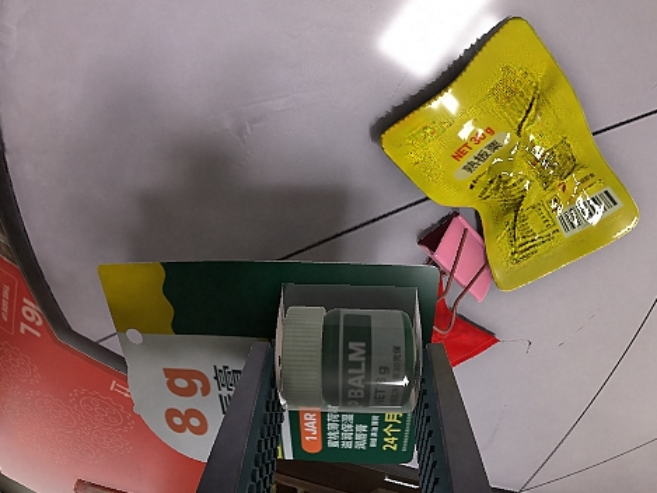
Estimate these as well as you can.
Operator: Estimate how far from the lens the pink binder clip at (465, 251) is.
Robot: It's roughly 189 millimeters from the lens.
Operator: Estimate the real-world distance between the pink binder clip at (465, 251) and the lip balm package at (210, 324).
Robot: I'd say 120 millimeters.
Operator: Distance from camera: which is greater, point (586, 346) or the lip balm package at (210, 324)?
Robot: Looks like point (586, 346).
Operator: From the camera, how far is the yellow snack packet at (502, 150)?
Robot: 158 millimeters from the camera.
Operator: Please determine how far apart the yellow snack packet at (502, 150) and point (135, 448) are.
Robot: It's about 580 millimeters.
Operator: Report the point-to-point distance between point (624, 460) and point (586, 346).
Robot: Estimated: 257 millimeters.
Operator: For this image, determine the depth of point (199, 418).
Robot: It's about 149 millimeters away.
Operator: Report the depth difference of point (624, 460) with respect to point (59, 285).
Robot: Depth difference is 113 millimeters.
